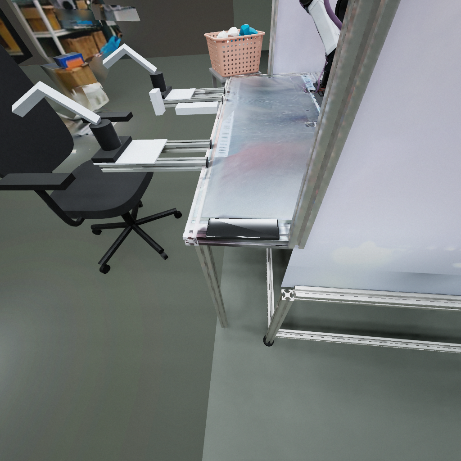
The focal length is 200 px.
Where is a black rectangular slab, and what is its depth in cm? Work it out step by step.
Pixel: (250, 233)
Edges: (207, 228), (279, 229)
Apparent size = √((279 - 207)² + (229 - 228)²) = 72 px
Physical size ≈ 15.1 cm
Depth = focal length × physical size / apparent size = 200 × 15.1 / 72 = 41.9 cm
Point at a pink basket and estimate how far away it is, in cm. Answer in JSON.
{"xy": [210, 42], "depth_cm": 116.9}
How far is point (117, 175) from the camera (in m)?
1.101
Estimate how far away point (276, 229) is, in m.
0.417
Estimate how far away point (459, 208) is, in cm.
29.8
